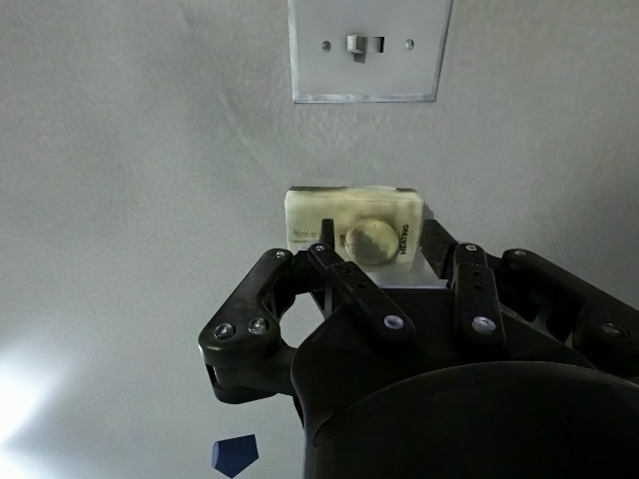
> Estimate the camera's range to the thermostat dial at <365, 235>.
~20.9 centimeters
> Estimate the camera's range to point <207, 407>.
~40.8 centimeters
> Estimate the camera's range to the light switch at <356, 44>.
~17.7 centimeters
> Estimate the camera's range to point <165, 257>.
~28.1 centimeters
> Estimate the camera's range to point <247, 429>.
~43.4 centimeters
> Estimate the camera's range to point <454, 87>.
~20.1 centimeters
